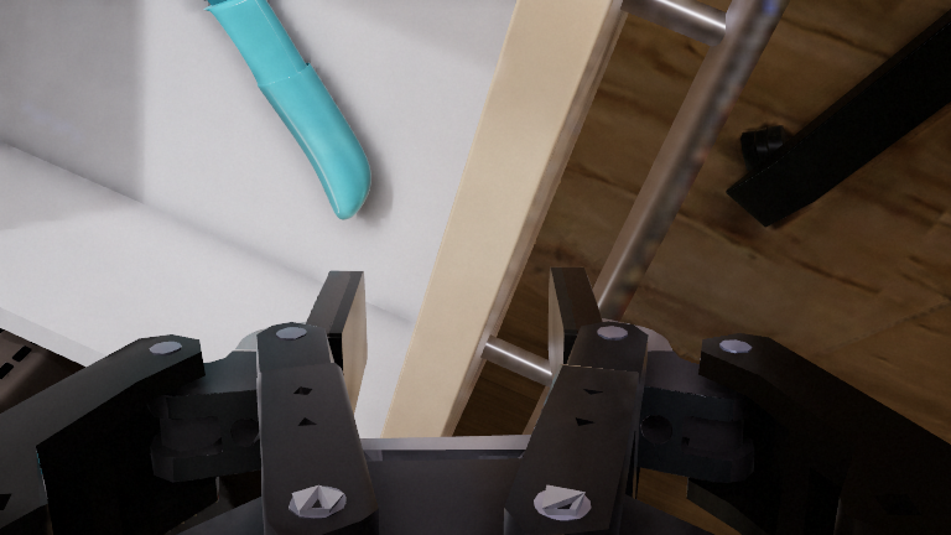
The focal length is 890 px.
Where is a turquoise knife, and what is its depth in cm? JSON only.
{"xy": [302, 120], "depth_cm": 31.1}
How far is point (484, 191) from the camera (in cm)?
20.5
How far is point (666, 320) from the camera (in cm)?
124.3
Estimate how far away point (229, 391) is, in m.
0.139
